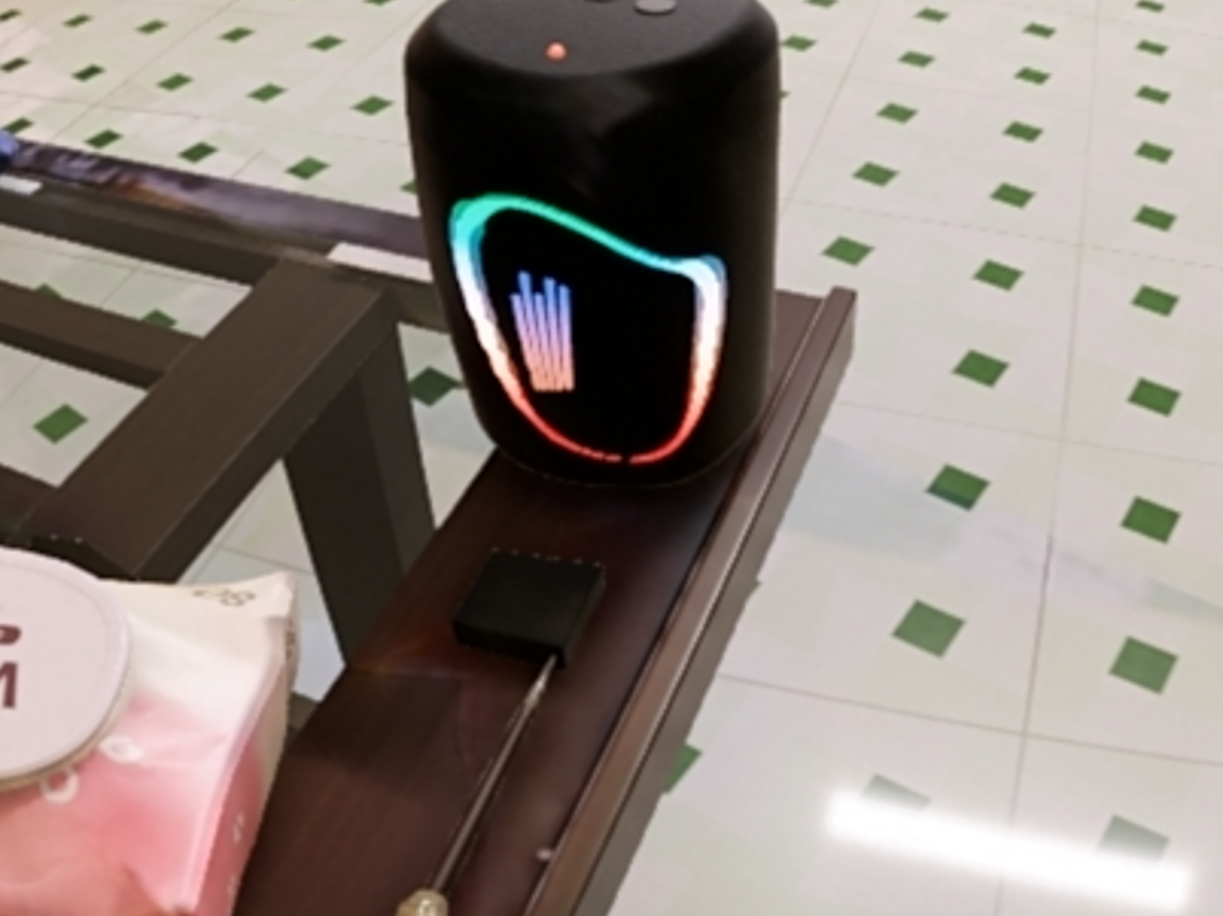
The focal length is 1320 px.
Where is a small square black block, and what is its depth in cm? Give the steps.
Pixel: (549, 622)
Edge pixels: (468, 589), (589, 619)
Size in the image = √((589 - 468)² + (619 - 589)²) = 125 px
Real size ≈ 3.3 cm
Depth = focal length × real size / size in the image = 1320 × 3.3 / 125 = 34.8 cm
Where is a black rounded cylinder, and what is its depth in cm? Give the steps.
Pixel: (573, 299)
Edge pixels: (419, 219), (778, 219)
Size in the image = 778 - 419 = 359 px
Real size ≈ 9.6 cm
Depth = focal length × real size / size in the image = 1320 × 9.6 / 359 = 35.3 cm
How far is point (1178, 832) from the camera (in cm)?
75.0
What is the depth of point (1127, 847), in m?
0.742
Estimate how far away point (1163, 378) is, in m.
1.120
